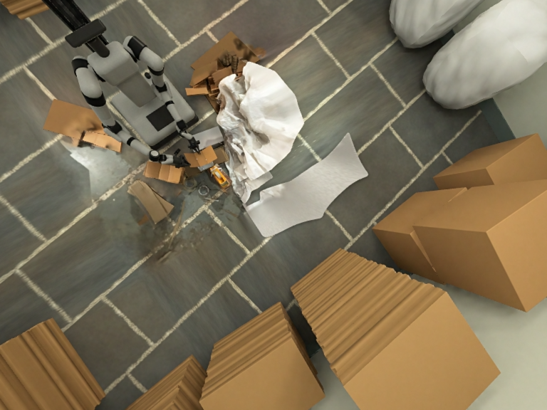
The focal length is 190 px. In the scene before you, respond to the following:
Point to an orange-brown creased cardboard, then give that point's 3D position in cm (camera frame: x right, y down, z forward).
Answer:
[196,161], at (-65.1, -36.9, 159.7)

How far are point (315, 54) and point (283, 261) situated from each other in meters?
2.142

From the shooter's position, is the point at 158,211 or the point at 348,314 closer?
the point at 348,314

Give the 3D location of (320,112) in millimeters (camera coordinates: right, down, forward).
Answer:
(480, -949, 1951)

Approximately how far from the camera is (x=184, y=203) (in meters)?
1.746

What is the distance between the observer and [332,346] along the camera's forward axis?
40.20 inches

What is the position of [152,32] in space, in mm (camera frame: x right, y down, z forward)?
(-1125, -1601, 1757)

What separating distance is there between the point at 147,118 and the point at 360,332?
81.93 inches

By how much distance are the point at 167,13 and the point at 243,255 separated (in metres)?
2.396

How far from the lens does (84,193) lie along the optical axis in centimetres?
164.4

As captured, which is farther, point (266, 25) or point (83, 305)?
point (266, 25)

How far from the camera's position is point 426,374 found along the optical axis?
86.8 centimetres

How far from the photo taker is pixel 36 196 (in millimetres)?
1596

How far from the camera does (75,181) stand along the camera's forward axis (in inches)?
64.49

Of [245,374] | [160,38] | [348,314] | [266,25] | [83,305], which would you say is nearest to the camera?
[348,314]

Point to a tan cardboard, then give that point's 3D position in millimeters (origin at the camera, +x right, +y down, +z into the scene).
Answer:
[144, 197], at (-1128, -66, 1664)

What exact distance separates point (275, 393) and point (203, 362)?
2.673 ft

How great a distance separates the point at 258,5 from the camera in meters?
1.898

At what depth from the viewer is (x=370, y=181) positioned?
200.1cm

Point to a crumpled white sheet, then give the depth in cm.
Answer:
[269,129], 151.5 cm
